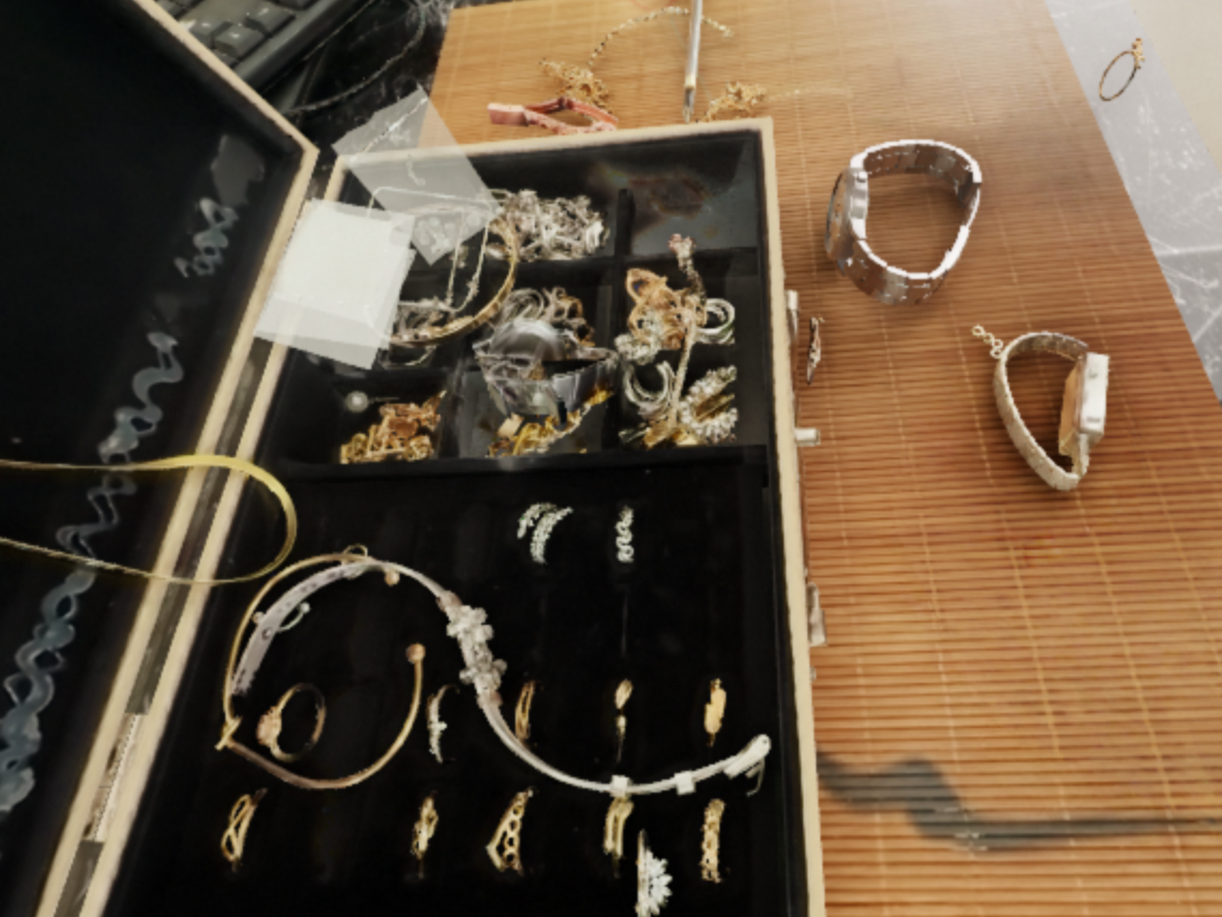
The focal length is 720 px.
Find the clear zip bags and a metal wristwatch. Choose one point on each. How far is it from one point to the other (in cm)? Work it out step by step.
Clear zip bags: pixel (424, 179), depth ≈ 28.4 cm
Metal wristwatch: pixel (956, 170), depth ≈ 29.5 cm
Gap across the image ≈ 21.3 cm
Depth gap = 29.5 − 28.4 = 1.1 cm
Total distance = √(gap across the image² + depth gap²) = √(21.3² + 1.1²) = 21.3 cm
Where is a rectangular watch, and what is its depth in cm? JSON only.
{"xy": [1072, 441], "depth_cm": 23.2}
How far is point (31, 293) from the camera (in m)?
0.20
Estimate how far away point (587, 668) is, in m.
0.20
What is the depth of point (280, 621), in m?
0.22
